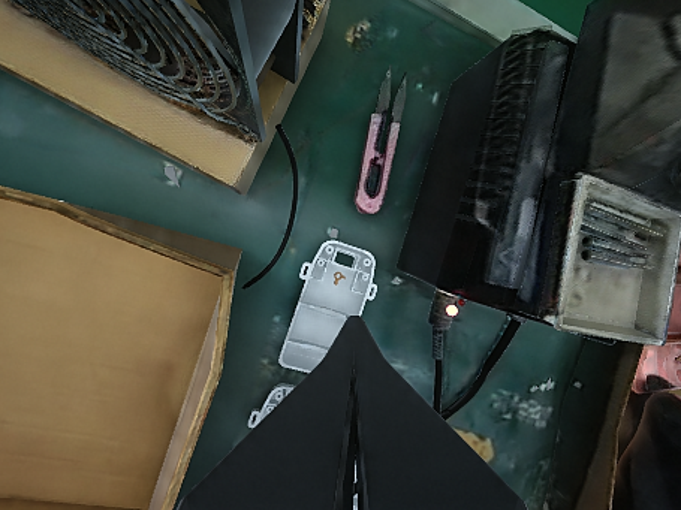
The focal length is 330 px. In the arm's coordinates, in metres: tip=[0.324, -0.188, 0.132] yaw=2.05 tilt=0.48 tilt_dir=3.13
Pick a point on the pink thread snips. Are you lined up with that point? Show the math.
Pink thread snips: pixel (377, 181)
Spot straight below the gripper: (318, 280)
Offset right in the image: about 0.043 m
Offset up in the image: about 0.067 m
Image right, in the arm's axes = (cos(yaw), sin(yaw)) = (cos(2.05), sin(2.05)) = (-0.461, 0.887)
Image up, in the arm's axes = (-sin(yaw), cos(yaw)) = (-0.887, -0.461)
Move = offset right * image right + offset up * image up = 0.043 * (-0.461, 0.887) + 0.067 * (-0.887, -0.461) = (-0.079, 0.007) m
New position = tip + move = (0.324, -0.188) + (-0.079, 0.007) = (0.245, -0.181) m
Length of the move = sqrt((-0.079)^2 + 0.007^2) = 0.079 m
Lined up (within 0.02 m)? 0.079 >= 0.02, so no
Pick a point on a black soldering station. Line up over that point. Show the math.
Black soldering station: pixel (469, 219)
Spot straight below the gripper: (318, 280)
Offset right in the image: about 0.070 m
Offset up in the image: about 0.039 m
Image right, in the arm's axes = (cos(yaw), sin(yaw)) = (cos(2.05), sin(2.05)) = (-0.461, 0.887)
Image up, in the arm's axes = (-sin(yaw), cos(yaw)) = (-0.887, -0.461)
Move = offset right * image right + offset up * image up = 0.070 * (-0.461, 0.887) + 0.039 * (-0.887, -0.461) = (-0.067, 0.044) m
New position = tip + move = (0.324, -0.188) + (-0.067, 0.044) = (0.257, -0.144) m
Length of the move = sqrt((-0.067)^2 + 0.044^2) = 0.080 m
Lined up before moving (within 0.02 m)? 0.080 >= 0.02, so no
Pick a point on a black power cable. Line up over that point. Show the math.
Black power cable: pixel (499, 350)
Spot straight below the gripper: (318, 280)
Offset right in the image: about 0.130 m
Offset up in the image: about -0.056 m
Image right, in the arm's axes = (cos(yaw), sin(yaw)) = (cos(2.05), sin(2.05)) = (-0.461, 0.887)
Image up, in the arm's axes = (-sin(yaw), cos(yaw)) = (-0.887, -0.461)
Move = offset right * image right + offset up * image up = 0.130 * (-0.461, 0.887) + (-0.056) * (-0.887, -0.461) = (-0.010, 0.141) m
New position = tip + move = (0.324, -0.188) + (-0.010, 0.141) = (0.314, -0.047) m
Length of the move = sqrt((-0.010)^2 + 0.141^2) = 0.141 m
Lined up before moving (within 0.02 m)? 0.141 >= 0.02, so no
